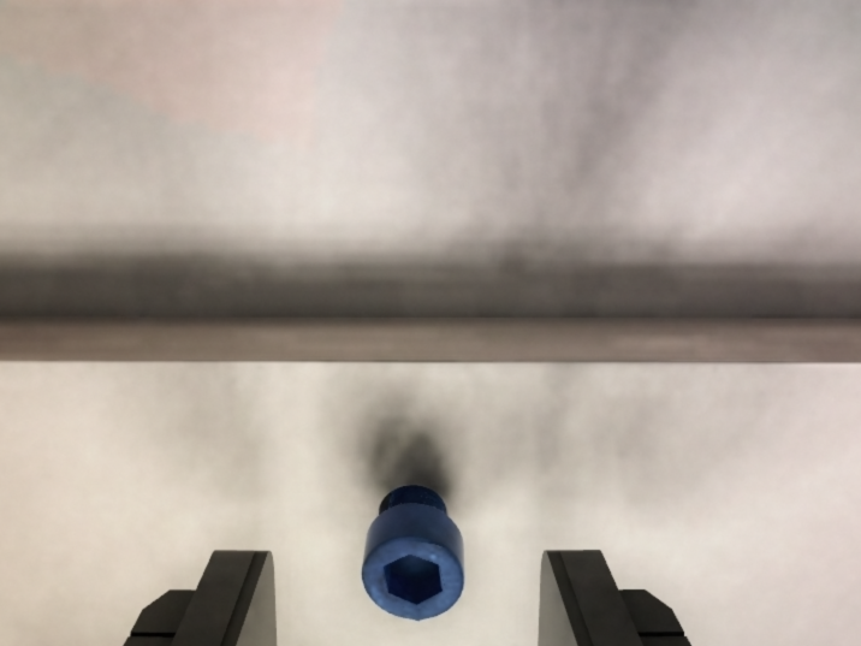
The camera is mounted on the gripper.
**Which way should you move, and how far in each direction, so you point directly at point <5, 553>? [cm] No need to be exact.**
6 cm left and 0 cm up

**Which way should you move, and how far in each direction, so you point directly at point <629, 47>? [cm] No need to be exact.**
3 cm right and 7 cm up

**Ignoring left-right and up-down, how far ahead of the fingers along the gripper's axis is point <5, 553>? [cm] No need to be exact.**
~2 cm

